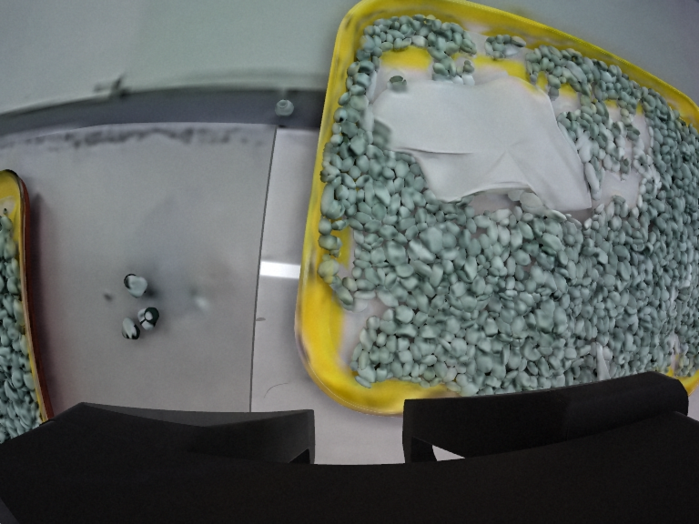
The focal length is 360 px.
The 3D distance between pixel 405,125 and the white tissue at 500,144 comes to 4.3 centimetres.
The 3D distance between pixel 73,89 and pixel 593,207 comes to 30.8 centimetres.
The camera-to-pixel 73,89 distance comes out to 15.7 centimetres.
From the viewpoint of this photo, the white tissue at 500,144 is 14.4 centimetres away.
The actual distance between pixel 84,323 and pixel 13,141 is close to 13.8 centimetres.
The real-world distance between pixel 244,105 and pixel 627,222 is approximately 21.0 centimetres.
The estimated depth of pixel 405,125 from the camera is 14.9 centimetres.
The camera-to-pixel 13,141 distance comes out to 15.5 centimetres.
